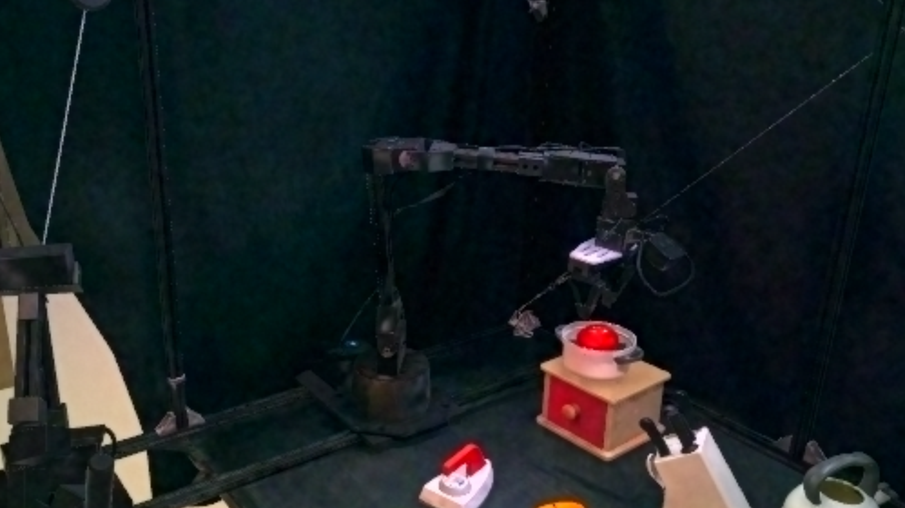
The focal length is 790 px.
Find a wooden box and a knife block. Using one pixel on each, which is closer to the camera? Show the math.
Wooden box: pixel (588, 421), depth ≈ 123.1 cm
Knife block: pixel (713, 492), depth ≈ 100.0 cm
Depths: 100.0 < 123.1
Closer: knife block
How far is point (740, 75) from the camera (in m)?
1.18
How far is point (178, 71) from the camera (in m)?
1.11
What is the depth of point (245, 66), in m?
1.16
